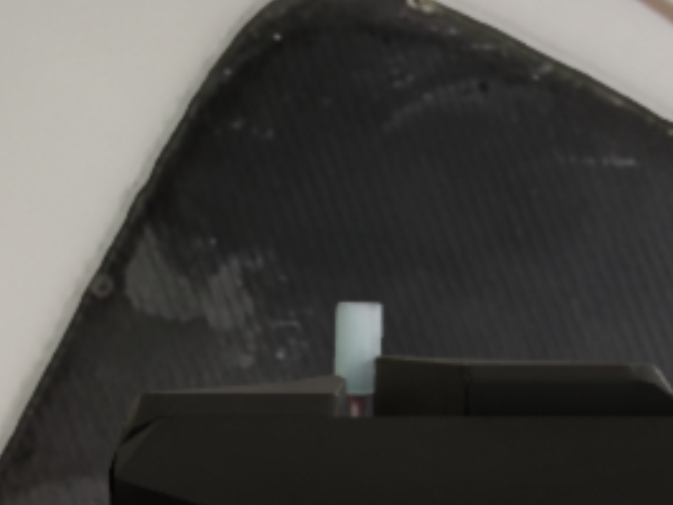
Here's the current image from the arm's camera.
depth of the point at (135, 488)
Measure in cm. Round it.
12 centimetres
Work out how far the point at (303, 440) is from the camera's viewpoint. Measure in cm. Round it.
13 centimetres
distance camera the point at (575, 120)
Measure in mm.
310 millimetres
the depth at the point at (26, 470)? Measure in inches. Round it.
12 inches
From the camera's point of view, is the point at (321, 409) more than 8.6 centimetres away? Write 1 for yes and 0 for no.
1
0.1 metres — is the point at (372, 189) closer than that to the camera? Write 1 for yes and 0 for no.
0
